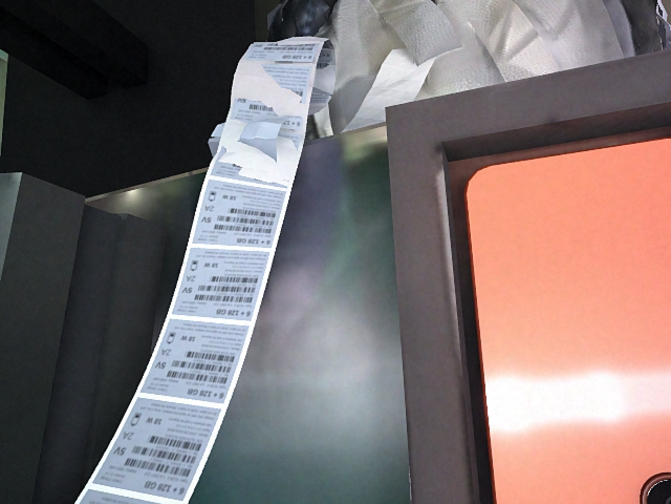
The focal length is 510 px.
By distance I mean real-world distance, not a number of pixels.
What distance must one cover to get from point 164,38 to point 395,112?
0.931 meters

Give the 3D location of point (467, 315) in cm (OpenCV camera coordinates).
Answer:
(4.9, 2.4, 19.0)

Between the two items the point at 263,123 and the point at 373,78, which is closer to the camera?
the point at 263,123

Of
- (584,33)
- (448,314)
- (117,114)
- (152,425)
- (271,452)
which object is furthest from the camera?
(117,114)

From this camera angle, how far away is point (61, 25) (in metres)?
0.797

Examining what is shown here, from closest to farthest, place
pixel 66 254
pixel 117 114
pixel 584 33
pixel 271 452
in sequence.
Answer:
pixel 66 254, pixel 271 452, pixel 584 33, pixel 117 114

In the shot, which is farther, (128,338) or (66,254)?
(128,338)

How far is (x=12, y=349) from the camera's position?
20.2 cm

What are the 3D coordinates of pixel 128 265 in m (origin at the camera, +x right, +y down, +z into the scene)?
(-0.109, 0.007, 0.268)

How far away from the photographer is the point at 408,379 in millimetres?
172

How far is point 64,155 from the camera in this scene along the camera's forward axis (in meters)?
1.011

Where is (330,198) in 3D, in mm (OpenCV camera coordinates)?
(-2, -28, 266)

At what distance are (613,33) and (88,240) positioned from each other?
433 mm

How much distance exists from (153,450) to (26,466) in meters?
0.063

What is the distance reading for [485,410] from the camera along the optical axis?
0.567ft

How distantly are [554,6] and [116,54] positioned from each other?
741 millimetres

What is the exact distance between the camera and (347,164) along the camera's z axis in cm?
26.6

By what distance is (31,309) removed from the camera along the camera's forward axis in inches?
8.27

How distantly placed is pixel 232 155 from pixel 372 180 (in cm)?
7.4

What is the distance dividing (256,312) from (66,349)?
0.094 metres

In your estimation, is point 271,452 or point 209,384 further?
point 271,452

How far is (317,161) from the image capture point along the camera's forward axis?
0.273 metres

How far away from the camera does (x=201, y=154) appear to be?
0.900 metres
